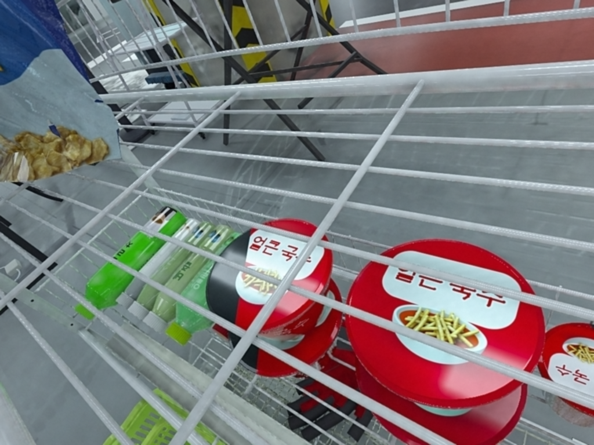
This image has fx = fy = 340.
The vector from the folding table near (229, 64) to the snack rack near (448, 81) has a length of 115.1 cm.
The snack rack near (448, 81) and the folding table near (229, 64) differ in depth, and the closer of them is the snack rack.
Between the point at (288, 201) and the point at (283, 269), the lens is nearest to the point at (283, 269).
Looking through the camera, the point at (445, 339) is about 22.5 cm away.
Looking through the camera, the point at (366, 98) is about 151.7 cm away.
